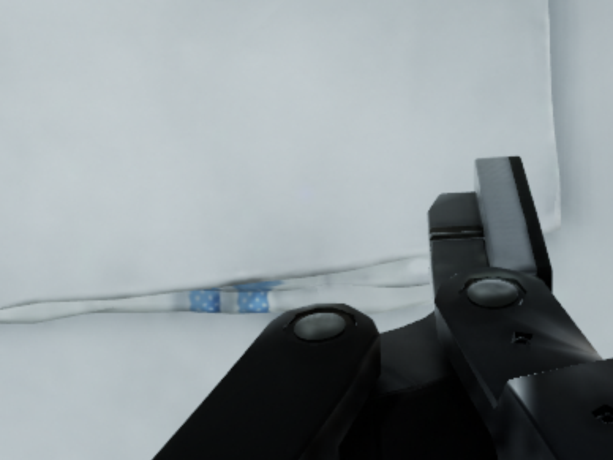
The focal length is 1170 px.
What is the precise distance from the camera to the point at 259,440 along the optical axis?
0.10 m

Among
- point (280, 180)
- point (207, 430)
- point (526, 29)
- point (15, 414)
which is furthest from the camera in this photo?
point (15, 414)

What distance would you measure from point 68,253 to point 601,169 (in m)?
0.14

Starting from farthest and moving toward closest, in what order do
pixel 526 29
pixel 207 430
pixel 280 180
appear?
pixel 280 180, pixel 526 29, pixel 207 430

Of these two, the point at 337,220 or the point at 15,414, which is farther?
the point at 15,414

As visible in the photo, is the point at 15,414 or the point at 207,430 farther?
the point at 15,414

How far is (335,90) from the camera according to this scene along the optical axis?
0.29m

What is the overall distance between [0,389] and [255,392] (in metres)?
0.25

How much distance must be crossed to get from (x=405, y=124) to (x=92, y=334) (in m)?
0.11

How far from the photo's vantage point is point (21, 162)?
0.31 meters

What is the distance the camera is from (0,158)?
12.12 inches

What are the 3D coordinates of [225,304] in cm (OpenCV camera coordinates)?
(-2.2, 2.0, 32.3)

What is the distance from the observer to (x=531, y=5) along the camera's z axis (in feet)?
0.93

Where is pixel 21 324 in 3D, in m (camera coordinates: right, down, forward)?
(-0.079, 0.026, 0.335)

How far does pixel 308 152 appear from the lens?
0.30 m

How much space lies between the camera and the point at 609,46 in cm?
29.2

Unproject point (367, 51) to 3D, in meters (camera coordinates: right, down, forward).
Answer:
(0.015, -0.045, 0.290)

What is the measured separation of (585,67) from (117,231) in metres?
0.13

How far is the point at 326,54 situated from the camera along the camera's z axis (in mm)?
291

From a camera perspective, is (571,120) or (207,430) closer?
(207,430)

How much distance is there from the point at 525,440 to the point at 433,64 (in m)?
0.20

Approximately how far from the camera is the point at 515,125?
0.29 metres

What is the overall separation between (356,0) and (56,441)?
0.522ft
